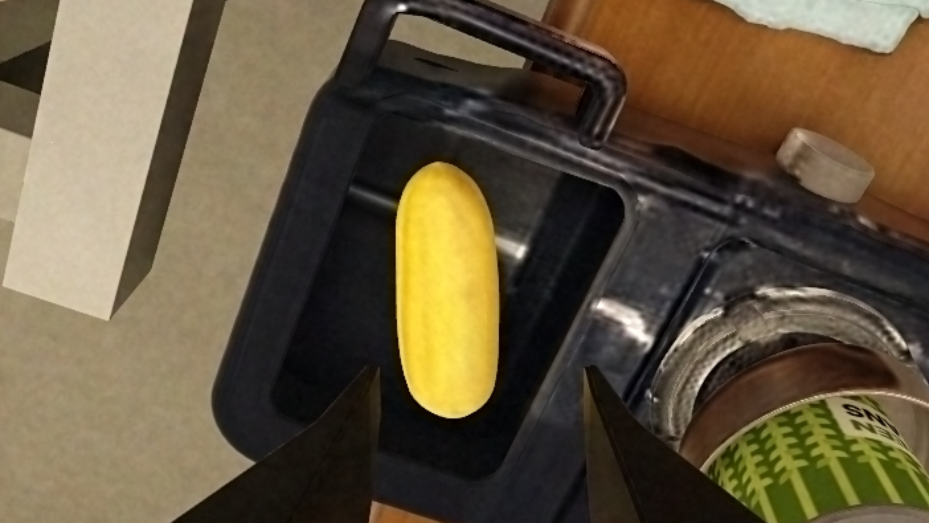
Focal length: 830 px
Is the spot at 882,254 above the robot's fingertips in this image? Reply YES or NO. YES.
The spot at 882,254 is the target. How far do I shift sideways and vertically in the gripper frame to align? Move 11.9 centimeters to the right and 1.2 centimeters up.
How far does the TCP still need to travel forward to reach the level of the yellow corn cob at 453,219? Roughly 7.1 centimeters ahead of the tips.
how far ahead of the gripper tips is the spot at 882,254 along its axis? Estimated 7.2 centimeters.
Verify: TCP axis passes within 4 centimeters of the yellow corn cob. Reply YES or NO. YES.
